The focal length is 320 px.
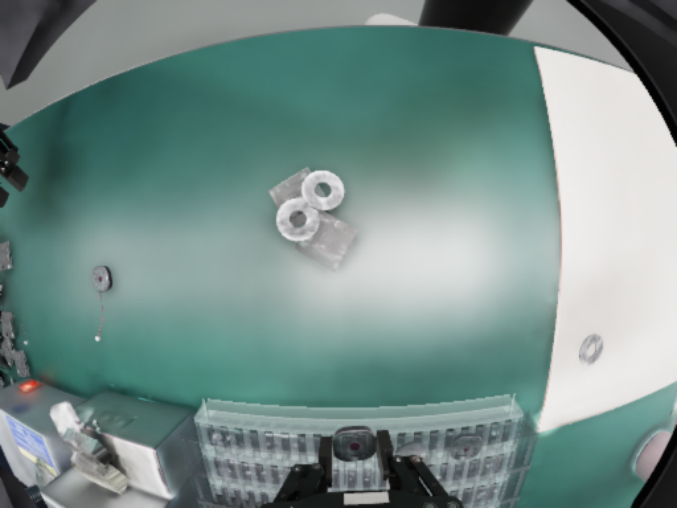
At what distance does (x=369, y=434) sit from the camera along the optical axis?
16.9 centimetres

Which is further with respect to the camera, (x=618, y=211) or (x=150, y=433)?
(x=618, y=211)

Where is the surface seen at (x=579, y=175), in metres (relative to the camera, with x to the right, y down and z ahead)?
(0.232, -0.076, 0.238)

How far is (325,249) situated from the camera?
247 millimetres

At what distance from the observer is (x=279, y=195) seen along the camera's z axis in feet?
0.82

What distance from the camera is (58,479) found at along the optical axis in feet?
0.54

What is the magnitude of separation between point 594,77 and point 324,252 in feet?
1.16

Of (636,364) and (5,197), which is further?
(636,364)

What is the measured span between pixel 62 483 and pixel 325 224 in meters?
0.36

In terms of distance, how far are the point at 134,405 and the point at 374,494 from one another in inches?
10.59

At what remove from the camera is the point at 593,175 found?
237 mm

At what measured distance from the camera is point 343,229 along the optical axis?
244 mm

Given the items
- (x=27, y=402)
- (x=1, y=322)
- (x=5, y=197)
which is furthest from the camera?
(x=1, y=322)

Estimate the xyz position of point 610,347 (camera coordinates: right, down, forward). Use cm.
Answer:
(28.7, 9.8, 24.0)

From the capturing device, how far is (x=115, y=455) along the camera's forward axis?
19.3cm

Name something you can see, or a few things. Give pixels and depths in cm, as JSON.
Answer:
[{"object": "flat ring", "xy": [335, 197], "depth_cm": 24.8}]

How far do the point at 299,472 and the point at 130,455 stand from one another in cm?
17.5

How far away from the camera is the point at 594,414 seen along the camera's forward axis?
0.24m
